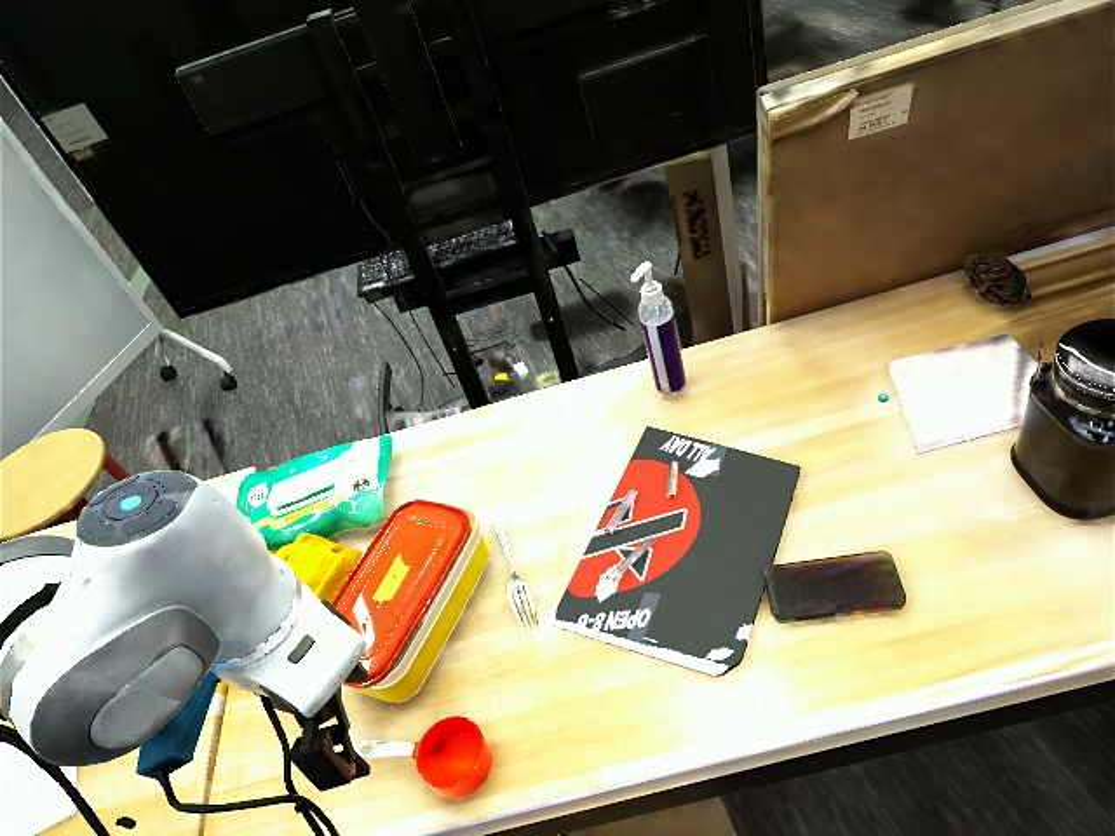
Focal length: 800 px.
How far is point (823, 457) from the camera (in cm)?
99.1
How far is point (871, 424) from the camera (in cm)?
100.8
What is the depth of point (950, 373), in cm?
102.5
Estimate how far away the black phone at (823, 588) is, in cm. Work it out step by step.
True size ≈ 13.8 cm
Edge pixels: (766, 596), (900, 578)
Size in the image = √((900 − 766)² + (596 − 578)²) = 135 px
Distance from the camera = focal length × true size / size in the image = 800 × 13.8 / 135 = 81.8 cm
